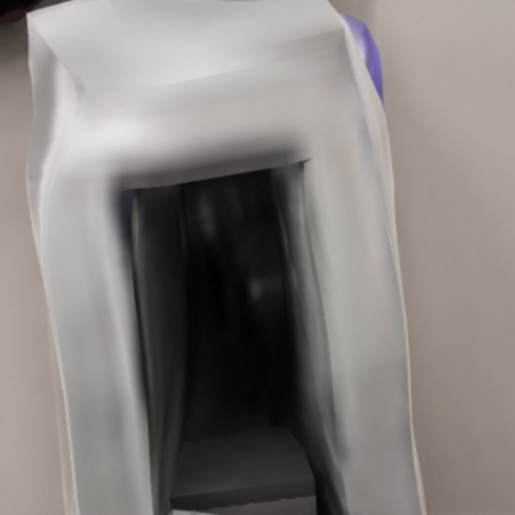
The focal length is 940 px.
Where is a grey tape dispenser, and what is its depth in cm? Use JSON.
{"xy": [260, 286], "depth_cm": 20.8}
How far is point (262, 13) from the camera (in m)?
0.166
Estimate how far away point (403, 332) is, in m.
0.146
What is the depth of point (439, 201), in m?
0.250
